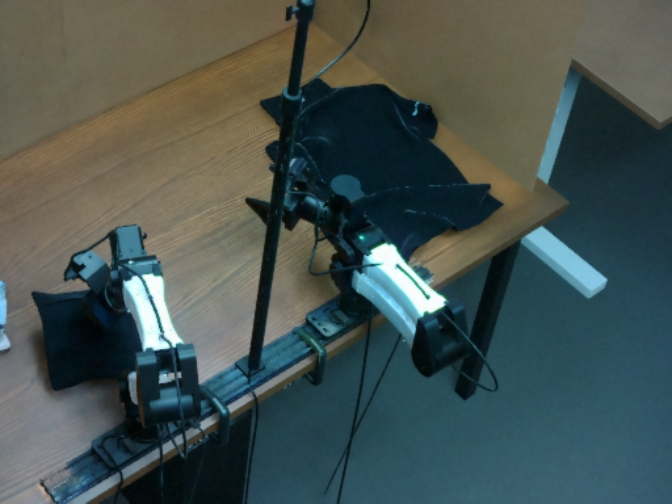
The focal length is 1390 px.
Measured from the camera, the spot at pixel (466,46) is 300cm away.
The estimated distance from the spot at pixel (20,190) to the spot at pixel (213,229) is 41cm.
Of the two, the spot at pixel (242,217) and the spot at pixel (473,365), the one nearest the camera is the spot at pixel (242,217).
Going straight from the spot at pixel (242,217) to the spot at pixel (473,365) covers 86cm.
